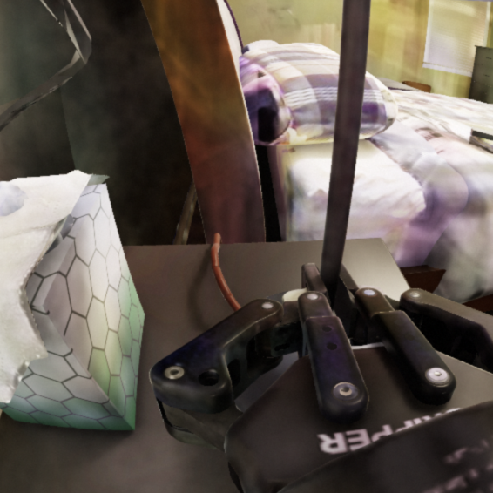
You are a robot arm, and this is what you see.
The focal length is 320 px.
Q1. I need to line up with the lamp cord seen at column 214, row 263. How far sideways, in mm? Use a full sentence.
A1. The lateral offset of the lamp cord seen at column 214, row 263 from the gripper fingertips is 74 mm to the left.

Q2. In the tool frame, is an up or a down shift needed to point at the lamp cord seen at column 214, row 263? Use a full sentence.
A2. To aim directly at the lamp cord seen at column 214, row 263, the end effector must shift, in its own frame, down.

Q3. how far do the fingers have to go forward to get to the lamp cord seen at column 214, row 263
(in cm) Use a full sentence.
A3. Projected onto the approach axis, the distance from the fingertips to the lamp cord seen at column 214, row 263 comes to 9.9 cm.

